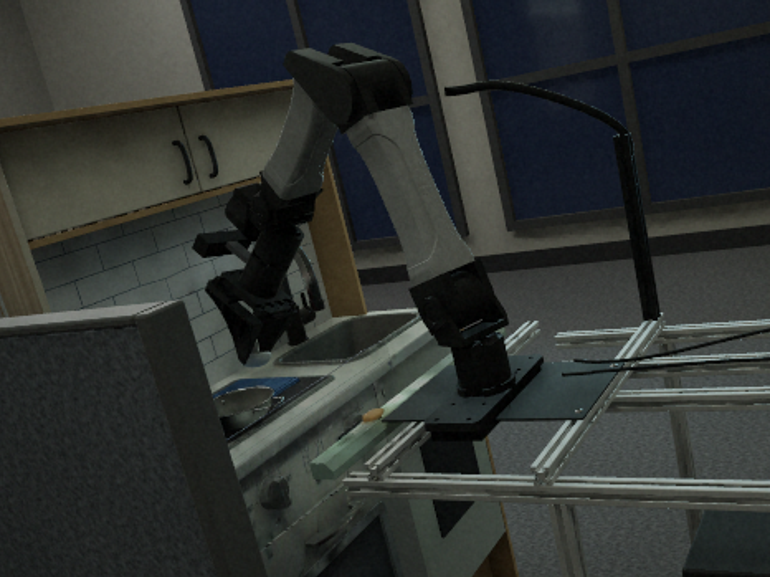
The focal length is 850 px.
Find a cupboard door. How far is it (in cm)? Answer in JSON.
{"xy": [149, 164], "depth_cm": 116.9}
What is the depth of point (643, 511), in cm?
194.1
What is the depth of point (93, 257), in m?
1.151
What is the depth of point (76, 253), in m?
1.129
